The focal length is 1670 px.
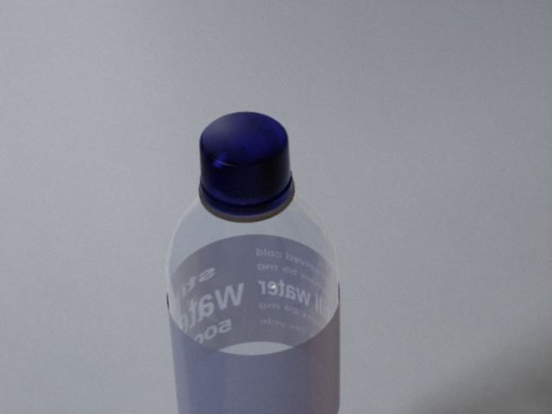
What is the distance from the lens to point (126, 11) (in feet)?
3.280

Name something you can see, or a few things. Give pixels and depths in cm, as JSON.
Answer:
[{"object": "water bottle", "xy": [269, 313], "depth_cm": 56.6}]

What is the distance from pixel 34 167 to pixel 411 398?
0.255 meters

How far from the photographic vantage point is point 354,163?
0.888 meters

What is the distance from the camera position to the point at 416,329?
795mm

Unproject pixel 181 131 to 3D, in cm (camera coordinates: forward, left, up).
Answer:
(91.3, 5.2, 4.1)

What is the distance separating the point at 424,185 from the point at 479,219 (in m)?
0.038

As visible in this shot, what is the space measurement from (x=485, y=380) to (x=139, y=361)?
0.529ft

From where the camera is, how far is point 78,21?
0.994 meters

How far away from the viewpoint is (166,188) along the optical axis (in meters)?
0.877

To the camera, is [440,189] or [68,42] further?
[68,42]

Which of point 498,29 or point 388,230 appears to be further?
point 498,29

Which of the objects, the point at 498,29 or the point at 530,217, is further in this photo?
the point at 498,29

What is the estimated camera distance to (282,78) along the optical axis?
0.946 meters

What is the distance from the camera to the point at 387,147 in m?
0.897

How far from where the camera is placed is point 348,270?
82.7cm

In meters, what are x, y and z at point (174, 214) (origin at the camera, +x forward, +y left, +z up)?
(0.862, 0.052, -0.004)

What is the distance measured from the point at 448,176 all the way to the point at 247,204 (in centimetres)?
34.1
